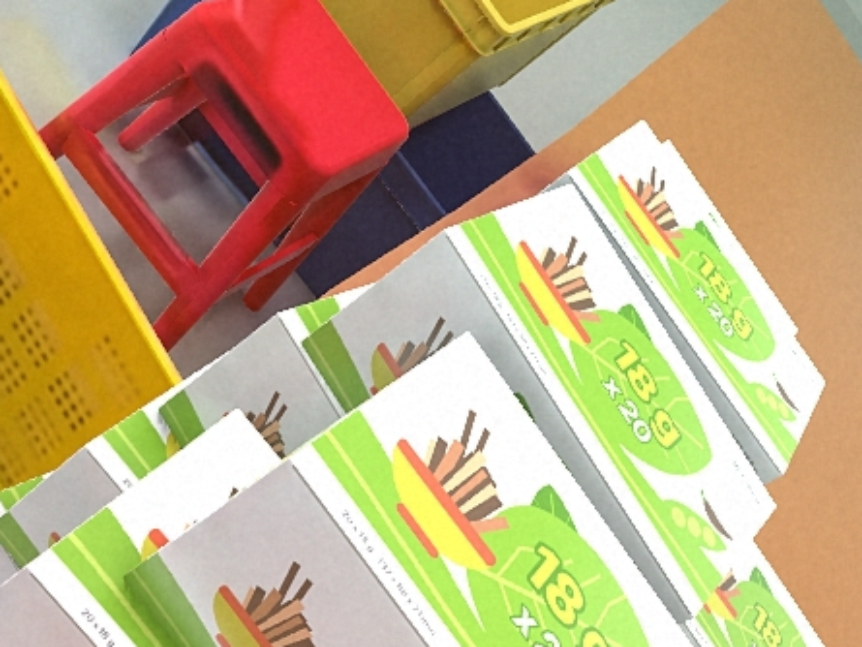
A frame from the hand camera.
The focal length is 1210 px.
Prompt: Determine whether the red stool located at (237,55) is wider than 0.9m. True or false?
Response: False.

Prompt: Distance of the red stool located at (237,55) from the lens? Reply in plain English.
Response: 1.42m from the camera.

